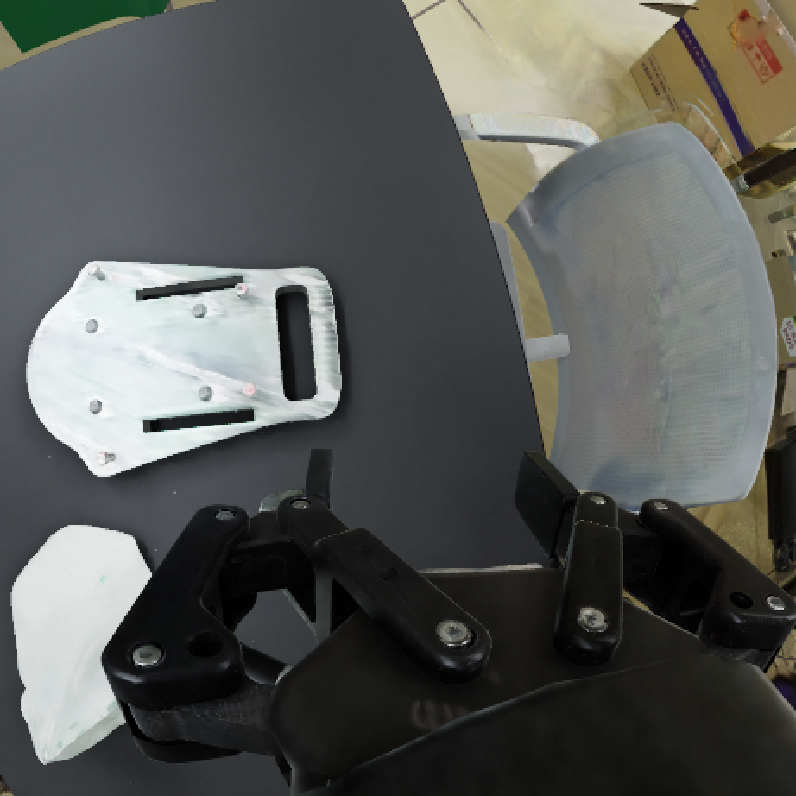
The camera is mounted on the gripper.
<question>Left or right: which way must the jaws travel to line up with the whitish plate seen at [90, 389]?</question>
<answer>left</answer>
<question>Does the end effector have to travel left to line up with the surface at [194, 277]? Reply YES or NO.</question>
<answer>YES</answer>
<question>Is the surface at [349, 346] on the gripper's line, within 12 millimeters? Reply YES or NO.</question>
<answer>NO</answer>
<question>depth from camera for the whitish plate seen at [90, 389]
[mm] Number only.</question>
<answer>367</answer>
